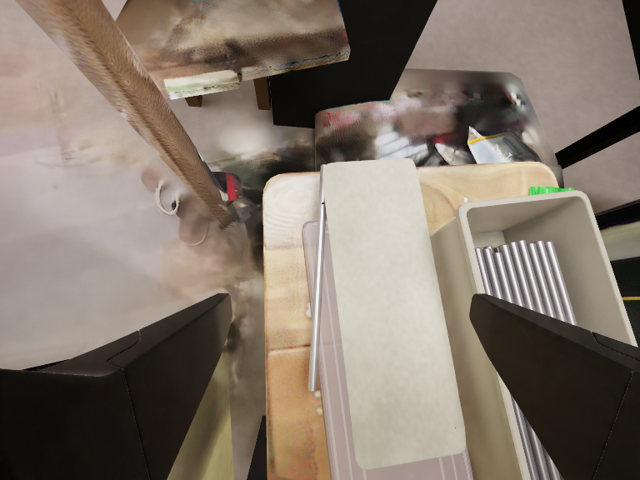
Please verify whether the lens is less than 19 cm from the single silver rod at <315, 355>. Yes or no? no
If I'm looking through this camera, how far away is the surface at <334, 197>? A rough figure will do. about 27 cm
From the camera's point of view, is the beige rectangular slab at <382, 339> or the surface at <155, 357> farther away? the beige rectangular slab at <382, 339>
Say which is more distant from the camera: the surface at <273, 307> or the surface at <380, 78>. the surface at <380, 78>
How far does the camera sit from the surface at <472, 346>? A rough figure will do. about 24 cm
depth from camera for the surface at <442, 324>
A rough figure will do. about 26 cm
How far into the scene is the surface at <526, 318>, counting from the camera? A rough figure will do. about 8 cm
